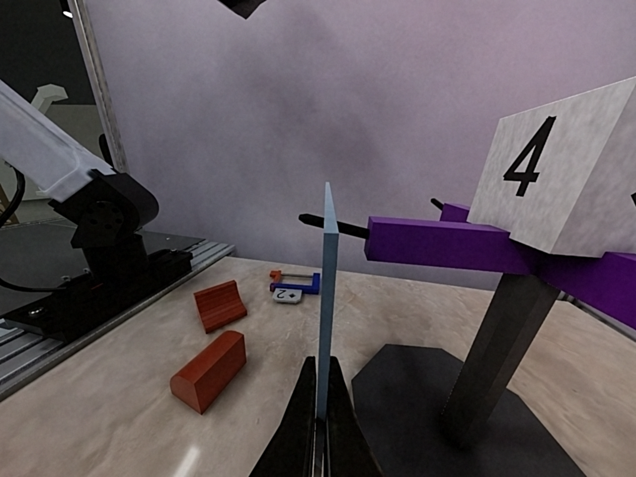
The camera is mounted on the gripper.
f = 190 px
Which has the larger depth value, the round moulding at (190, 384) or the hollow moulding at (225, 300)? I'd go with the hollow moulding.
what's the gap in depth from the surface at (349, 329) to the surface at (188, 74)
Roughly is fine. 13 cm farther.
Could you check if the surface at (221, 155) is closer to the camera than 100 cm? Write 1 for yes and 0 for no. 1
